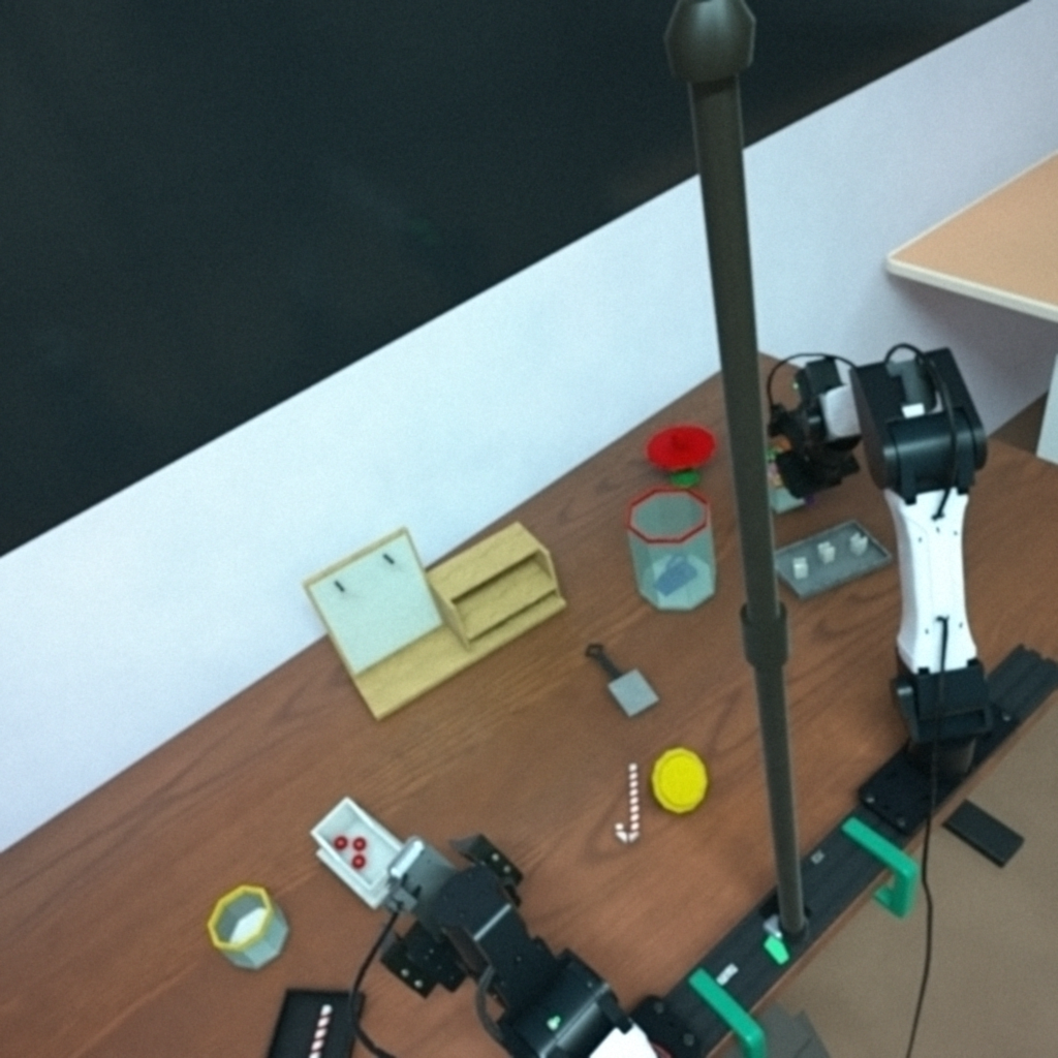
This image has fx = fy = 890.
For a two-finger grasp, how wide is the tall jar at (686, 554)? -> Roughly 111 mm.
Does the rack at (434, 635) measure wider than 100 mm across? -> Yes.
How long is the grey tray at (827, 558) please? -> Roughly 149 mm.
